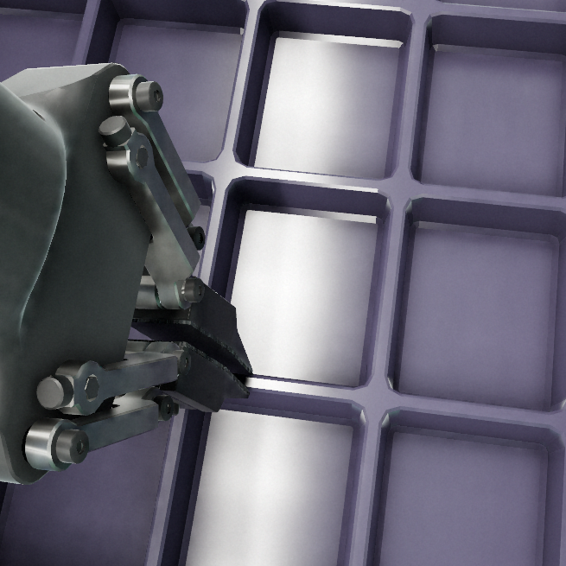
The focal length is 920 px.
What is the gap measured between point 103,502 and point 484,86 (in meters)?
0.198

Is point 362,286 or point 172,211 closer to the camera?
point 172,211

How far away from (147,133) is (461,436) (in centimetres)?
15.0

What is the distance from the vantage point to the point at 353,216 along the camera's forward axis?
322 millimetres

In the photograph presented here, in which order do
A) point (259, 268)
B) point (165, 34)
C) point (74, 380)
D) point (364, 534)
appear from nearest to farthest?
point (74, 380) < point (364, 534) < point (259, 268) < point (165, 34)

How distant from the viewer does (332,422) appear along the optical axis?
0.300 metres

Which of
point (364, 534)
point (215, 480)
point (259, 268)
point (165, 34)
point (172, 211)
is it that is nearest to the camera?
point (172, 211)

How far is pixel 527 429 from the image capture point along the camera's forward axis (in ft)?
0.920

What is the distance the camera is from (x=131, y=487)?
0.299 meters

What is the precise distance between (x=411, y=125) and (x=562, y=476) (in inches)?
4.92

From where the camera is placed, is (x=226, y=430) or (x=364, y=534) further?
(x=226, y=430)

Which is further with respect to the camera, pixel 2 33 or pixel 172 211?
pixel 2 33

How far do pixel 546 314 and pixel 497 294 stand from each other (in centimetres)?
1.8

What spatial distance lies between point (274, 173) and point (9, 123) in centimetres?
16.2

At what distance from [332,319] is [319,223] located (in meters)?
0.036

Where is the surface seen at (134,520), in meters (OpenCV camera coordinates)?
(-0.048, 0.076, 0.296)

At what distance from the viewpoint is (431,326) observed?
308 mm

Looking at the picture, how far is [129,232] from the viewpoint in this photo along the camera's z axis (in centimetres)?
21.0

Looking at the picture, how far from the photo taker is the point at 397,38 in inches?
13.44

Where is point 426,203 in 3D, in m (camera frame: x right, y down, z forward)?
(0.048, -0.027, 0.308)

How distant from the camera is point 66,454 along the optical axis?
0.574 ft

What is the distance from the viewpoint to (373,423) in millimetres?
281

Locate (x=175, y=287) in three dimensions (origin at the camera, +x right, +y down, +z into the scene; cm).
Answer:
(-2.7, 0.1, 23.2)
